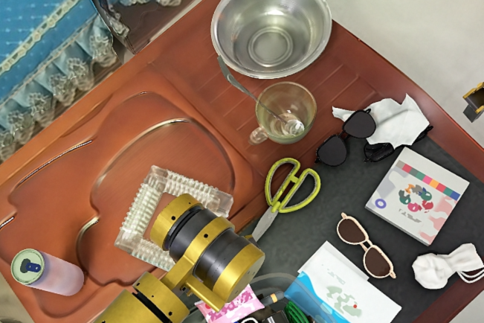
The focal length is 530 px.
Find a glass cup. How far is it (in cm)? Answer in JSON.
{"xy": [282, 94], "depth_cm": 98.9}
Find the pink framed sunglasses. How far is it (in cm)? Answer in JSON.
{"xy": [346, 225], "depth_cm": 92.3}
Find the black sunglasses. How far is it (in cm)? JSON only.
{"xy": [330, 148], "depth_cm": 96.1}
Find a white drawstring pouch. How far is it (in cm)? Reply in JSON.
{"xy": [457, 260], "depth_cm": 88.0}
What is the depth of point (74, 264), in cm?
99.5
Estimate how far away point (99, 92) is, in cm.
110.1
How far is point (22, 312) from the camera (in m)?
0.980
